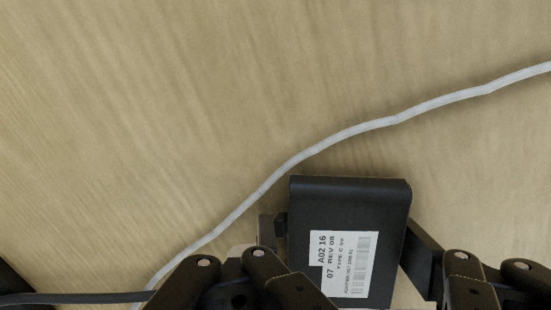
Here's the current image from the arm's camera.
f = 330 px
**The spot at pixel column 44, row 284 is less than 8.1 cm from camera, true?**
nope

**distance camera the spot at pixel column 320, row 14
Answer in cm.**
12.3

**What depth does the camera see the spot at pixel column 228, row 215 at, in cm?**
16.9

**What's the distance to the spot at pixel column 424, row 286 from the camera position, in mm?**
133

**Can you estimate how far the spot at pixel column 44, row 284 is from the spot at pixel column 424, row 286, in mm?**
211

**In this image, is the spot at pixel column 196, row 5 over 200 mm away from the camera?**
nope

